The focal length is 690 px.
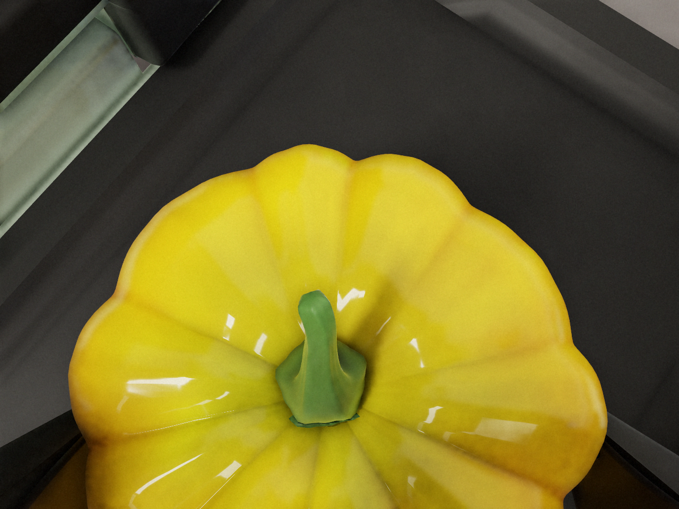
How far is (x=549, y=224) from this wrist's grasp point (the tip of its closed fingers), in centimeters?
8.4

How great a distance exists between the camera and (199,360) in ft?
0.292

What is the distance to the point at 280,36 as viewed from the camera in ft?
0.612

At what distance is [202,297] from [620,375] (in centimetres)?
11.7

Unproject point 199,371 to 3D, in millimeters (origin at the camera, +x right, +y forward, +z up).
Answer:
(-18, 89, -15)

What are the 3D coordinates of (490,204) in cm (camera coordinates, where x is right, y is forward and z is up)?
(3.9, 17.8, 1.3)

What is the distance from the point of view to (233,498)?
0.086m

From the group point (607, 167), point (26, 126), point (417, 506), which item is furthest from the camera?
point (607, 167)

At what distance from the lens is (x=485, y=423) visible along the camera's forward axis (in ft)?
0.287

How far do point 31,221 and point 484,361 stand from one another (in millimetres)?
122

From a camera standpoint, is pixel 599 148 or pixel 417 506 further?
pixel 599 148

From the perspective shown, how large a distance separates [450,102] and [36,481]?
0.137 meters

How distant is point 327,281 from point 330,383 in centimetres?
1.8

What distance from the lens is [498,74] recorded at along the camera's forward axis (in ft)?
0.618

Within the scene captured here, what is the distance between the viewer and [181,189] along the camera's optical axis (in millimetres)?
178

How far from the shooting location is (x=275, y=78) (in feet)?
0.615

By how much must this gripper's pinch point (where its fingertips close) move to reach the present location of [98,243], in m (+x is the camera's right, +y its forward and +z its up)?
(-0.060, 0.044, 0.035)

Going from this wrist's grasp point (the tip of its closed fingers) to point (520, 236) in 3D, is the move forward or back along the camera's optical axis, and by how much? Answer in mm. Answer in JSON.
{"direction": "forward", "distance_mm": 50}

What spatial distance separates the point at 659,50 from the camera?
0.592 ft

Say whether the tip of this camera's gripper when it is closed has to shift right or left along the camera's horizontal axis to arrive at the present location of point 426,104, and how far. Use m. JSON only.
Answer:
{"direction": "right", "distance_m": 0.023}

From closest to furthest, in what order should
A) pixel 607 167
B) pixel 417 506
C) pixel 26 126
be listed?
pixel 417 506, pixel 26 126, pixel 607 167

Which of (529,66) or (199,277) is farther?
(529,66)

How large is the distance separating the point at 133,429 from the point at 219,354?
1.5cm

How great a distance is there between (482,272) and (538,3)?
0.390 feet

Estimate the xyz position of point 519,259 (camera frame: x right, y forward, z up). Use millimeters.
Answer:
(25, 96, -1)

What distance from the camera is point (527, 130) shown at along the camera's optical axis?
184 mm

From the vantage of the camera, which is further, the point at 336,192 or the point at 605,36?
the point at 605,36
